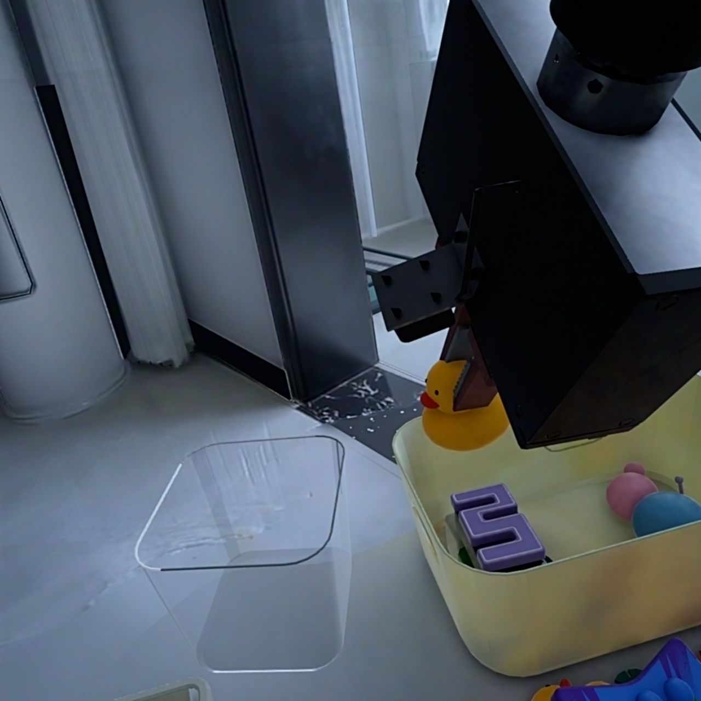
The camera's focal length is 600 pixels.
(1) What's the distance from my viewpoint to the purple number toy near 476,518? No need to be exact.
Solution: It's 40cm away.
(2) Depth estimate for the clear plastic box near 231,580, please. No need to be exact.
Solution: It's roughly 35cm from the lens.
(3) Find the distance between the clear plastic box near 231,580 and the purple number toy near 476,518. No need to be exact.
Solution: It comes to 16cm.
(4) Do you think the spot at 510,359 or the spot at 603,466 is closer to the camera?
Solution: It looks like the spot at 510,359 is nearer.
